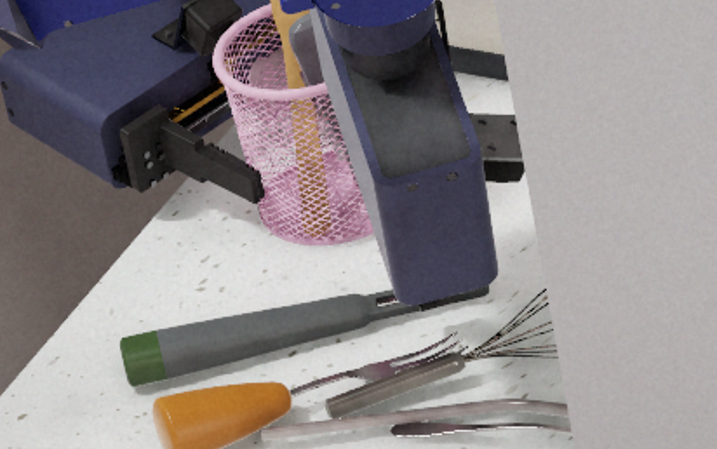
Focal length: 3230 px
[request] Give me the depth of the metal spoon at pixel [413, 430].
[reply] Roughly 1.44 metres
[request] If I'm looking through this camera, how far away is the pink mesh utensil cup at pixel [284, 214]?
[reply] Roughly 1.56 metres
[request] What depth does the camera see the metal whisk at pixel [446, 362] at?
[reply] Roughly 1.45 metres
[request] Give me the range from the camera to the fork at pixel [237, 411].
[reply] Roughly 1.44 metres
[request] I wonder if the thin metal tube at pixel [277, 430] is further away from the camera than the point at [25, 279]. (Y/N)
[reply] N
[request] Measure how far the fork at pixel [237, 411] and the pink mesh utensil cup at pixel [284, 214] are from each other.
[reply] Roughly 0.15 metres
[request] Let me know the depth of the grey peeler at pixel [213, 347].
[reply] Roughly 1.49 metres
